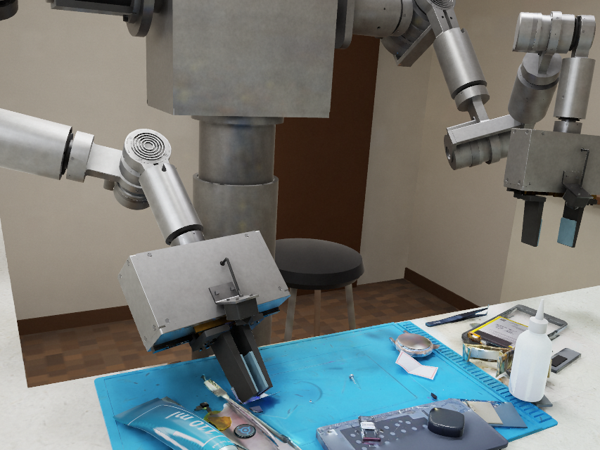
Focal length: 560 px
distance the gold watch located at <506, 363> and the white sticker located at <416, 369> About 10.1 centimeters.
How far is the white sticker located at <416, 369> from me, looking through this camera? I'd estimate 62.5 centimeters.
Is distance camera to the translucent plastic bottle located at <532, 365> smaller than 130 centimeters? Yes.
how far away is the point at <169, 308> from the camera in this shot It's 52.1 centimeters away.
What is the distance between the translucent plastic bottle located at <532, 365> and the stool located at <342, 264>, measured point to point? Straight line: 107.3 centimeters.
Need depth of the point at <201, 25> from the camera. About 85.6 centimeters from the camera.
